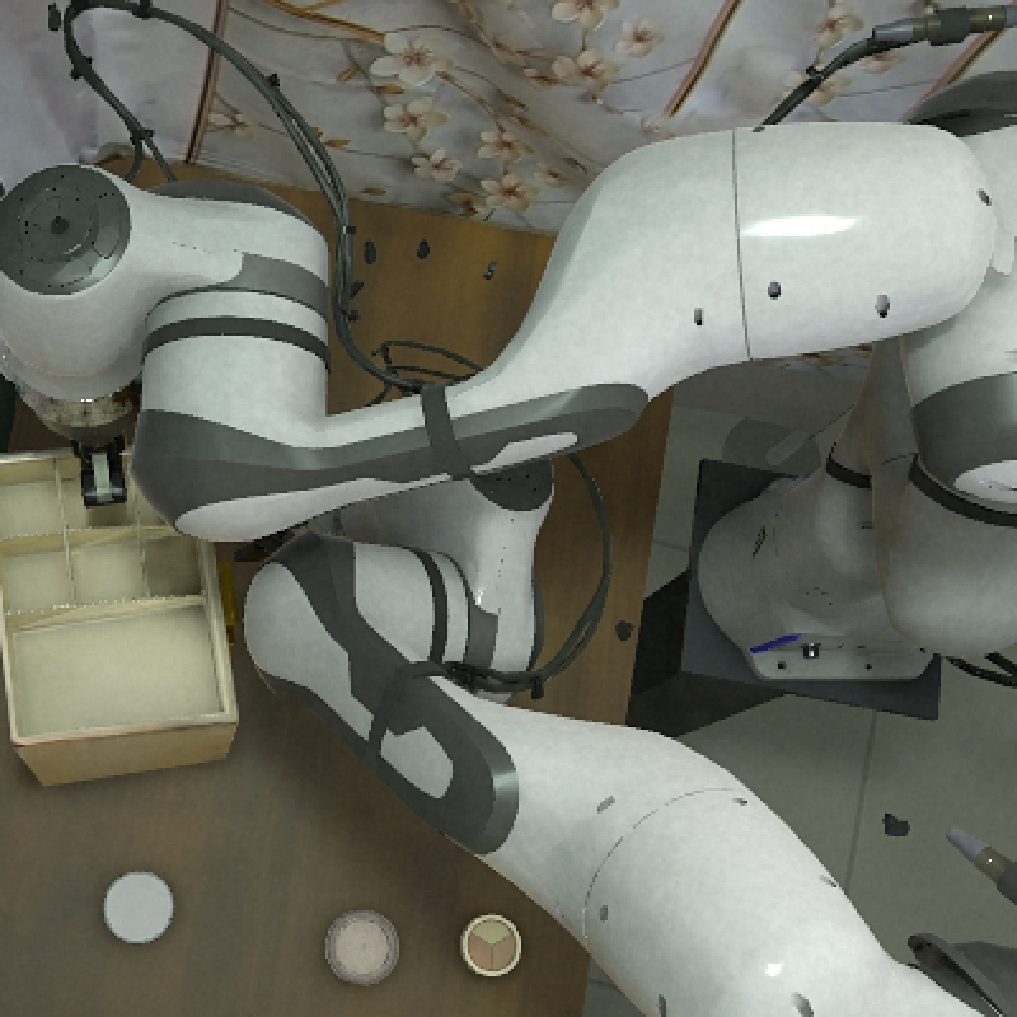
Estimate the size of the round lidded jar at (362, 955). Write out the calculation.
Real size ≈ 5.8 cm
Edge pixels: (362, 910), (362, 983)
Size in the image = 983 − 910 = 73 px
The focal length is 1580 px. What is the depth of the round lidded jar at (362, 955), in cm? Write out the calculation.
Depth = focal length × real size / size in the image = 1580 × 5.8 / 73 = 125.5 cm
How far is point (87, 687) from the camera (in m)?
1.109
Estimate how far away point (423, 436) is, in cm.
75.0
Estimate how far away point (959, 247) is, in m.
0.692
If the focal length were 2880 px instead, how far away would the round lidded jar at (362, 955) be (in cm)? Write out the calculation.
Depth = focal length × real size / size in the image = 2880 × 5.8 / 73 = 228.8 cm
